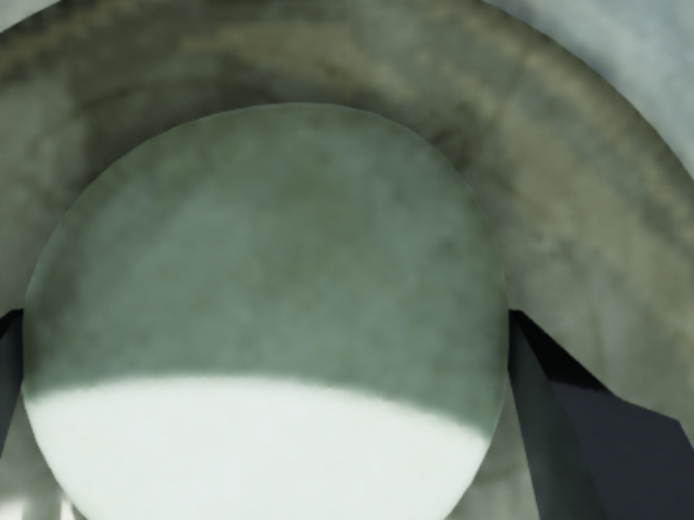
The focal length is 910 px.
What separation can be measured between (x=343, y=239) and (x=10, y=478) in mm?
84

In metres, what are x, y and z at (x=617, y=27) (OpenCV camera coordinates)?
(0.039, -0.034, 0.135)

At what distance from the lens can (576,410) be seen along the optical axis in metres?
0.107

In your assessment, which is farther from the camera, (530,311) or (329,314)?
(530,311)

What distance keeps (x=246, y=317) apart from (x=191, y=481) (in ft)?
0.084

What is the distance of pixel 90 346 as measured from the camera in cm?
13.0

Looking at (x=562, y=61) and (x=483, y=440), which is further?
(x=562, y=61)

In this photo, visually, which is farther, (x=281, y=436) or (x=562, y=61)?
(x=562, y=61)

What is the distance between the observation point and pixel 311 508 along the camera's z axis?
13.4 centimetres

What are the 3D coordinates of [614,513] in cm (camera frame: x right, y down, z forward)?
(2.7, 2.5, 9.2)

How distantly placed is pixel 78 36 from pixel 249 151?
46 millimetres

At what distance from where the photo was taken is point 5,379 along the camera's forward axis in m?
0.123

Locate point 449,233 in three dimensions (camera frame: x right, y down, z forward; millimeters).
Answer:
(15, -4, 132)

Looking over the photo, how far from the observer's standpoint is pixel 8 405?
12.4 centimetres

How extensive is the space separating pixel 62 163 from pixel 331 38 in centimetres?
5.3

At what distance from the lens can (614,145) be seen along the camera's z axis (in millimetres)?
160

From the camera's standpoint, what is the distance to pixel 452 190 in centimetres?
13.1

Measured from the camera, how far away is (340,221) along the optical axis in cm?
13.1

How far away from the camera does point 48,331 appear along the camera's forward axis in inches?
5.12

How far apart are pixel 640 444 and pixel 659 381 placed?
70 mm

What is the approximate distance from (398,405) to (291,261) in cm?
2.6
